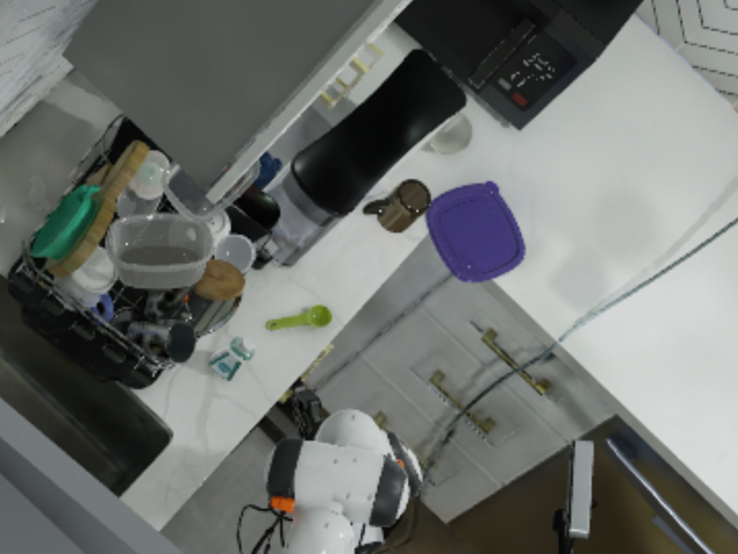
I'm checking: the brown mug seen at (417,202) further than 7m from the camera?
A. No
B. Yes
A
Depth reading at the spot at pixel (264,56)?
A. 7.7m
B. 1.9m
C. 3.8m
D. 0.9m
C
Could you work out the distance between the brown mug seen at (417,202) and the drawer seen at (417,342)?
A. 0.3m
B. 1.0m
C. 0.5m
C
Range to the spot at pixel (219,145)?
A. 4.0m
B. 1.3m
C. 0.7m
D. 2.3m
A
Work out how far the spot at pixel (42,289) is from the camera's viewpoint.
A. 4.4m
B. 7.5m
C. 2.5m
A
